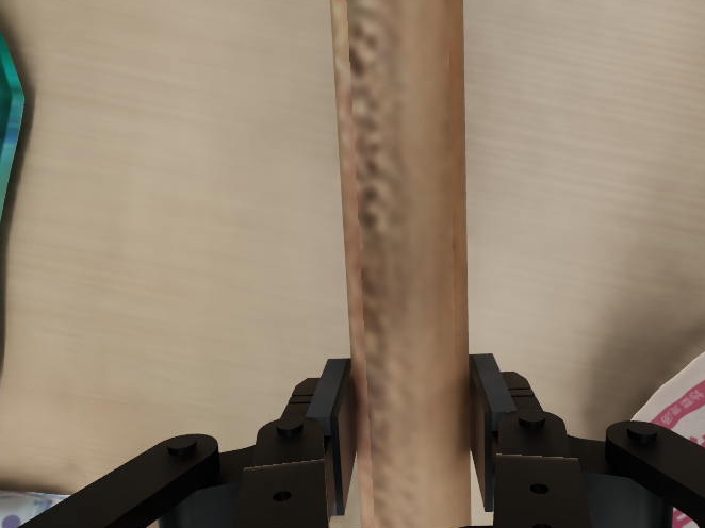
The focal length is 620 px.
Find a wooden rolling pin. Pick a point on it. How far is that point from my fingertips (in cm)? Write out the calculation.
Where the fingertips would meet: pixel (411, 402), depth ≈ 15.3 cm
Wooden rolling pin: pixel (413, 495), depth ≈ 14.1 cm
Ahead = object depth − fingertip depth = 14.1 − 15.3 = -1.2 cm
Right of the fingertips ≈ 0.0 cm
Down from the fingertips ≈ 1.9 cm
Total distance = √(ahead² + right² + down²) = √((-1.2)² + 0.0² + 1.9²) = 2.2 cm
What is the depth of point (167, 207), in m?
0.279
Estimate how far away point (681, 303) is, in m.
0.288
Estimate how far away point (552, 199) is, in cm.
27.7
